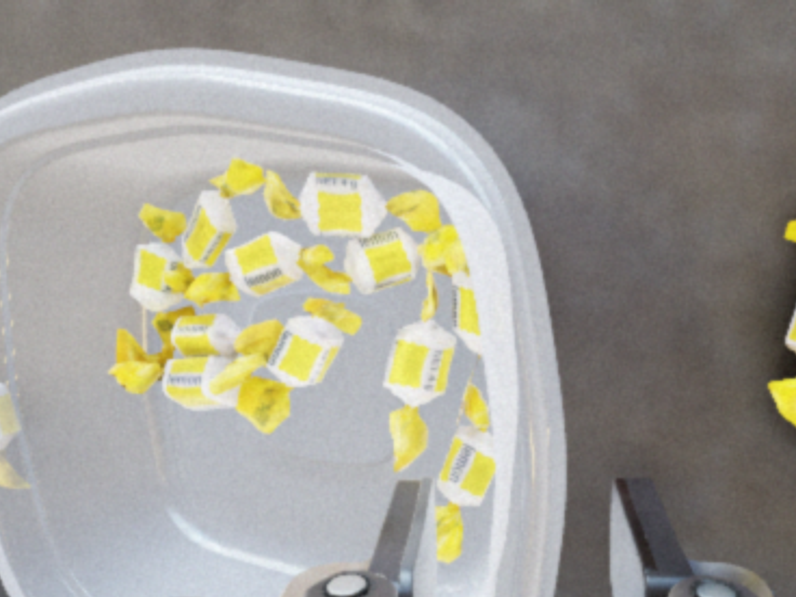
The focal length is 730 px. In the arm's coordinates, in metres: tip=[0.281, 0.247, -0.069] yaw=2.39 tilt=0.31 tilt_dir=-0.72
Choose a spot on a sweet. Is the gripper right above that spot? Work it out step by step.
Sweet: pixel (319, 206)
Where the gripper would land: (541, 495)
Offset right in the picture ≈ -0.077 m
Offset up in the picture ≈ 0.056 m
Picture right, in the arm's axes = (cos(yaw), sin(yaw)) = (cos(2.39), sin(2.39)) = (-0.731, 0.683)
Picture up, in the arm's axes = (-sin(yaw), cos(yaw)) = (-0.683, -0.731)
Move = offset right × picture right + offset up × picture up = -0.077 × (-0.731, 0.683) + 0.056 × (-0.683, -0.731) = (0.018, -0.094) m
Goal = tip + move = (0.281, 0.247) + (0.018, -0.094) = (0.299, 0.153) m
Length of the move = √(0.018² + (-0.094)²) = 0.096 m
Lined up (within 0.02 m)? 0.096 ≥ 0.02, so no
